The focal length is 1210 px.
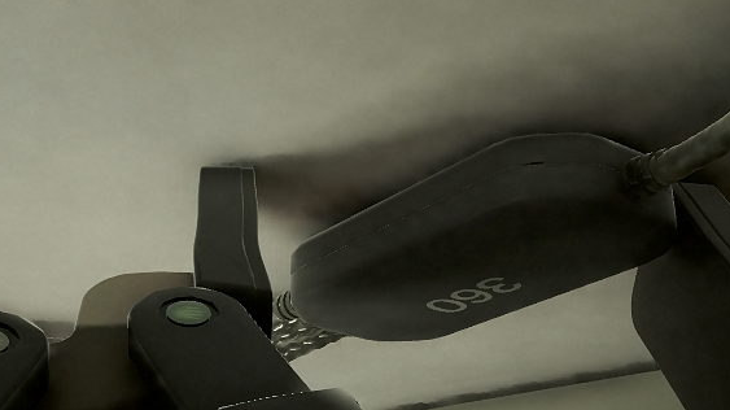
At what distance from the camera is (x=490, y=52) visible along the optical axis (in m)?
0.13

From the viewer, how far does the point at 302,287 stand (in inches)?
6.68

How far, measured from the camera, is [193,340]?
0.363 ft

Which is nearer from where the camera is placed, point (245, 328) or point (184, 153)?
point (245, 328)

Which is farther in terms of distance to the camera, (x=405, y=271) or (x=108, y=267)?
(x=108, y=267)

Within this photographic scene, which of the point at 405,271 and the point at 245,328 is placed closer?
the point at 245,328

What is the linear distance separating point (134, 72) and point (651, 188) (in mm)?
61

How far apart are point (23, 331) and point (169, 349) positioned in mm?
14

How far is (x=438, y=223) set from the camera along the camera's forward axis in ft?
0.49

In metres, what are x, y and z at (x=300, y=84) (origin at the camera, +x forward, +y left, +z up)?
(0.135, 0.007, 0.013)

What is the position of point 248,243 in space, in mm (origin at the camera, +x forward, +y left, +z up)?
(133, 13, -4)

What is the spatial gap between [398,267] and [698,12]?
5.2cm

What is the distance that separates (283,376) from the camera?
0.11 meters

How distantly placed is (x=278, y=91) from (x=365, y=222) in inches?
1.24

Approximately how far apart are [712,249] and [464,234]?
29mm

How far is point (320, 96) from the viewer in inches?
5.41

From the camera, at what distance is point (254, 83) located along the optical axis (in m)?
0.13

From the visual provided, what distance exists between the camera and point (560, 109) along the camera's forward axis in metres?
0.14

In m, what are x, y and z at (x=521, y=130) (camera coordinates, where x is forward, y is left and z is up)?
(0.146, -0.019, 0.009)

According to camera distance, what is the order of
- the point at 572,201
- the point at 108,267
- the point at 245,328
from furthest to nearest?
the point at 108,267, the point at 572,201, the point at 245,328

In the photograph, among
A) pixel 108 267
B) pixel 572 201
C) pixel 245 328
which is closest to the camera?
pixel 245 328

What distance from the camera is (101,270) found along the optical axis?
186 mm

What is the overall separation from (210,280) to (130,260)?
0.06m
